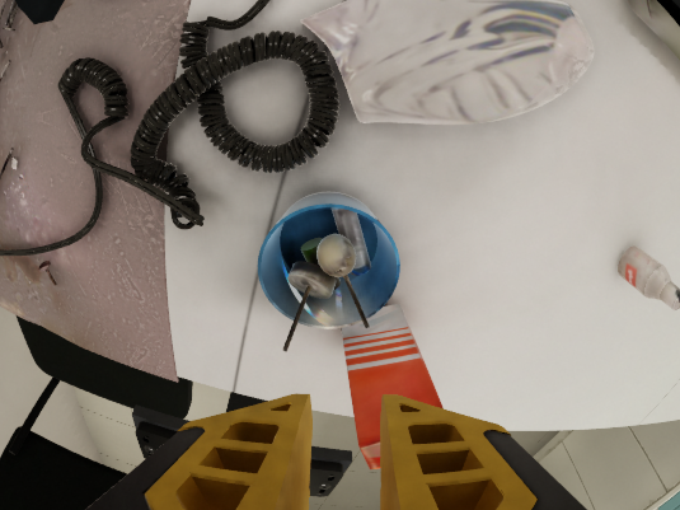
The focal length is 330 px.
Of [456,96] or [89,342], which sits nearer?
[456,96]

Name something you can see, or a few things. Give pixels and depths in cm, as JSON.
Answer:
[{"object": "crumpled plastic bag", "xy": [453, 24], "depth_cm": 10.6}, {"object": "black coiled cord", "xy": [205, 70], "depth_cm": 11.3}, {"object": "felt bob", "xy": [331, 249], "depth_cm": 14.6}, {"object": "white glue bottle", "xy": [642, 279], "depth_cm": 16.1}]

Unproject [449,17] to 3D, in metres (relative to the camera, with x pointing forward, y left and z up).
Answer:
(0.104, -0.043, 0.096)

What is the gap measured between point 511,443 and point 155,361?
0.24m

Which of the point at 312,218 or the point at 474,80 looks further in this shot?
the point at 312,218

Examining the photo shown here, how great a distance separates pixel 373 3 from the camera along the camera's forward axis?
0.355ft

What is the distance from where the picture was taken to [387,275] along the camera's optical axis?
15.5 cm

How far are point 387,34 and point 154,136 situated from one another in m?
0.11

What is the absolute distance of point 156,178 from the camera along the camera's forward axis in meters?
0.14

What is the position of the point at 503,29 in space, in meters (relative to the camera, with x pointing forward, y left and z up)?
(0.104, -0.066, 0.094)

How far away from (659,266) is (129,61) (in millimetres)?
339

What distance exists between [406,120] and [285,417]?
0.12m

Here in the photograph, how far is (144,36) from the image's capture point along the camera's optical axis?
119 mm

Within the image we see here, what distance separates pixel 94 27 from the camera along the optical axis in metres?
0.11

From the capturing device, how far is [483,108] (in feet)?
0.40

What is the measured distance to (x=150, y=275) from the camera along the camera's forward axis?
179mm

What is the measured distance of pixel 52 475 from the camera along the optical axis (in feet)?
1.21

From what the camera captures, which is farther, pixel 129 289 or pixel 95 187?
pixel 129 289
